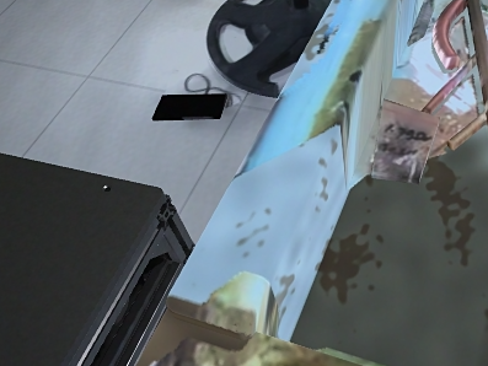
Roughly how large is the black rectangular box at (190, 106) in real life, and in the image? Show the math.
Real span: about 14.7 cm
Edges: (156, 108), (224, 106)
Span in the image = sqrt((224 - 156)^2 + (108 - 106)^2) = 68 px
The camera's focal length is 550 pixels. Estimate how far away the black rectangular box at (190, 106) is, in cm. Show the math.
Depth = focal length * real span / span in the image = 550 * 14.7 / 68 = 118.9 cm
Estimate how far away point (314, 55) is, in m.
0.257
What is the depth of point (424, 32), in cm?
33.3
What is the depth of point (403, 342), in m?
0.221
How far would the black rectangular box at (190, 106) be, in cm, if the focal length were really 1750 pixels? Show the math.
Depth = focal length * real span / span in the image = 1750 * 14.7 / 68 = 378.3 cm
